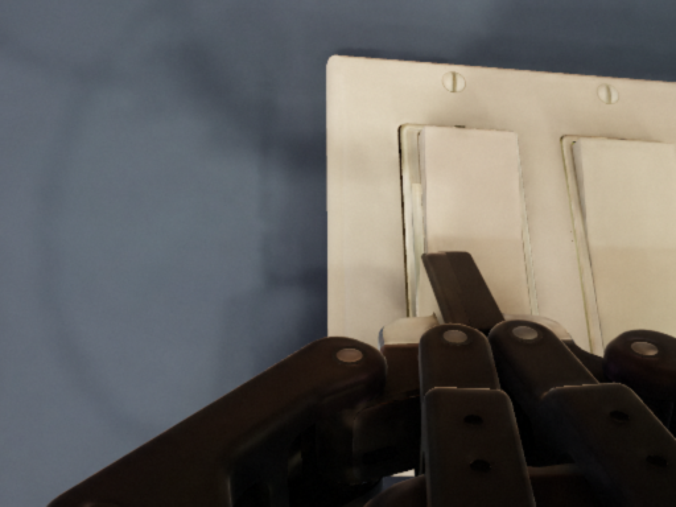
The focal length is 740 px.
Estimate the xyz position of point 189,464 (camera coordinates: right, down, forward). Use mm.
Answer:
(-19, 27, 93)

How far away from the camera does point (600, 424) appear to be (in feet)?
0.31

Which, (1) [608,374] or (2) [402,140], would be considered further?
(2) [402,140]

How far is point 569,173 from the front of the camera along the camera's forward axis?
201 millimetres

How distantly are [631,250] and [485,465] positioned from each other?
12.4cm

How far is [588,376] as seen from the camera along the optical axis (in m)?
0.11

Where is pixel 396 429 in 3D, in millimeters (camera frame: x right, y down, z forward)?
(9, 28, 119)

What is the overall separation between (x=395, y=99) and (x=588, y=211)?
0.06m

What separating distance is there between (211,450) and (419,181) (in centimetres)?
11.4

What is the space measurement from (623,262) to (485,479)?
124 mm

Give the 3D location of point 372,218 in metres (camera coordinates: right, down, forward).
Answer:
(0.009, -0.009, 0.188)

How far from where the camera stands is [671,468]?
87 mm

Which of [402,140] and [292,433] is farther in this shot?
[402,140]

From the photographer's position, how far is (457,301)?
14.3 centimetres

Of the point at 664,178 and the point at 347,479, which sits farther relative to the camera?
the point at 664,178

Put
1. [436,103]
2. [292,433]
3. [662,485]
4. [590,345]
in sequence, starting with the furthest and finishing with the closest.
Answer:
1. [436,103]
2. [590,345]
3. [292,433]
4. [662,485]

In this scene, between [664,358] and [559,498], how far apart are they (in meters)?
0.04

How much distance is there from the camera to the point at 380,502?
0.301ft

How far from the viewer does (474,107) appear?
0.676 feet

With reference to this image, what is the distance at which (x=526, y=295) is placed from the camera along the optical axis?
0.18m

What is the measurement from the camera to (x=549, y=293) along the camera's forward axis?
187mm

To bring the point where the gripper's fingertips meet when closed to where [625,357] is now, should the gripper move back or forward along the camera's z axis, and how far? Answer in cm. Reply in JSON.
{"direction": "back", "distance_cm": 5.3}

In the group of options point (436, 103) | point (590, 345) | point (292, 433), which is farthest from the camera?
point (436, 103)

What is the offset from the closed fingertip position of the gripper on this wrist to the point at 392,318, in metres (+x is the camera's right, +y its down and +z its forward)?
(-0.011, 0.007, 0.007)

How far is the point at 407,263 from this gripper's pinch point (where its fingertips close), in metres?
0.02

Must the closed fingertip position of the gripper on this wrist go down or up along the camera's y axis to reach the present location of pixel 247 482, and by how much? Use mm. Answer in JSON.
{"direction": "down", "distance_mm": 22}

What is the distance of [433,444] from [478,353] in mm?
30
